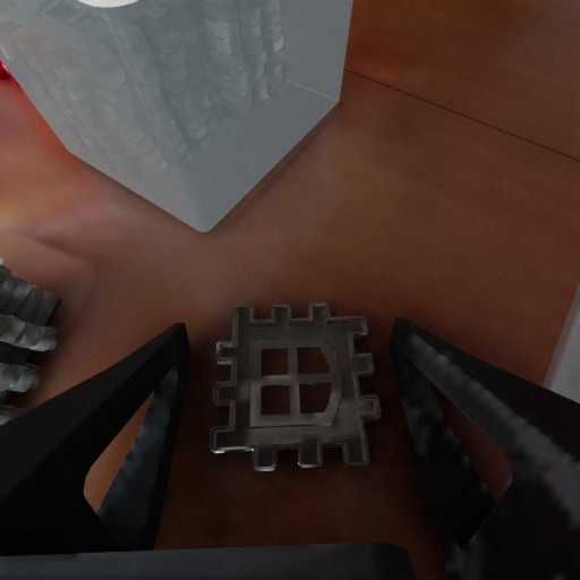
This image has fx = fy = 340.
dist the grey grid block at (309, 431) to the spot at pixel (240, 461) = 24 mm
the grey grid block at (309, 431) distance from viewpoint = 109 mm
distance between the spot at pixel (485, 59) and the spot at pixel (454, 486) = 242 mm
